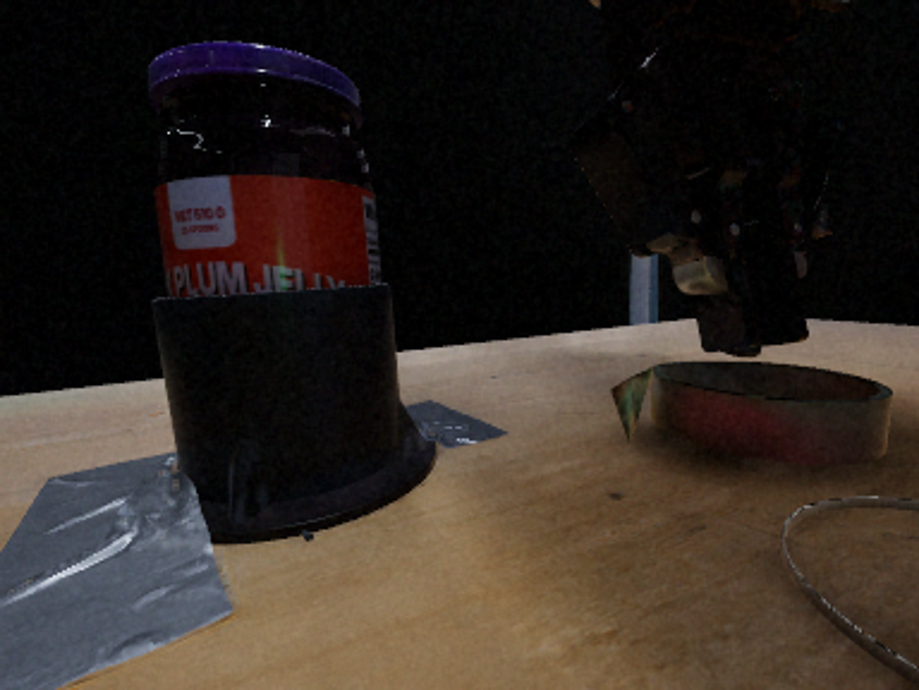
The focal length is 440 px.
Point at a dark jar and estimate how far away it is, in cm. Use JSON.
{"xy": [297, 197], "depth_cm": 13.0}
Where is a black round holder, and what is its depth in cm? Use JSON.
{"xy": [317, 389], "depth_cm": 13.5}
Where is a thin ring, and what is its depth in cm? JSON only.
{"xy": [807, 590], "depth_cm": 9.2}
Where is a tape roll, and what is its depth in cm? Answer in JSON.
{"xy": [829, 406], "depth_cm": 14.5}
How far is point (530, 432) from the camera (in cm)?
19.7
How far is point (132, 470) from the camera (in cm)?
17.5
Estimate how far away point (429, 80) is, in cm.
67.5
